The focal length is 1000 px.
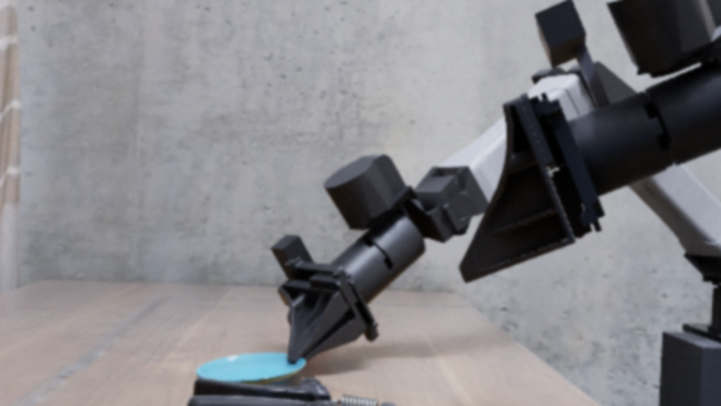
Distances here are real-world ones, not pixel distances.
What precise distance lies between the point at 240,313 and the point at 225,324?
4.48 inches

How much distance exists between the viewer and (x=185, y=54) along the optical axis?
1.790 meters

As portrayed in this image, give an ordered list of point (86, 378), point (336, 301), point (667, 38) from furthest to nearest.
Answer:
point (336, 301) → point (86, 378) → point (667, 38)

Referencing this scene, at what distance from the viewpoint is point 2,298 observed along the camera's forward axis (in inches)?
57.28

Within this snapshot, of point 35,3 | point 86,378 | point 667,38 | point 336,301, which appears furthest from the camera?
point 35,3

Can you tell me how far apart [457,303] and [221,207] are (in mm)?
468

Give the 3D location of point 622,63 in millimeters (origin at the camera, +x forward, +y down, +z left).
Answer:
(1806, -246, -463)

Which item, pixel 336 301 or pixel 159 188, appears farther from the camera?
pixel 159 188

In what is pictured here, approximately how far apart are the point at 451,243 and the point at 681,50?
3.812ft

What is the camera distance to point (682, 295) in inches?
71.11

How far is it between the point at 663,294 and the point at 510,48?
1.694ft

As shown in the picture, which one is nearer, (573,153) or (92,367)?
(573,153)

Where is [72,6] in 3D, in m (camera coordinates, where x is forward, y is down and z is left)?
(1.786, -0.352, 0.516)

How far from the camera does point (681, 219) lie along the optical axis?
122.9 cm

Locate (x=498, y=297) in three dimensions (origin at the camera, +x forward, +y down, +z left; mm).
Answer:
(1799, 170, -247)

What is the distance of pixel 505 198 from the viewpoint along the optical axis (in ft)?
2.192

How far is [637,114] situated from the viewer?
2.195 ft

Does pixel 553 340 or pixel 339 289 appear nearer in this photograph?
pixel 339 289

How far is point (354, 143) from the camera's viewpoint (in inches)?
70.68

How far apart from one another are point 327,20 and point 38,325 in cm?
83.7

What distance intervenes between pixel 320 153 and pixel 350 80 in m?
0.141

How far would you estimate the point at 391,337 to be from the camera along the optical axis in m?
1.202

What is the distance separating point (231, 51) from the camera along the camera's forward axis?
1.792 metres
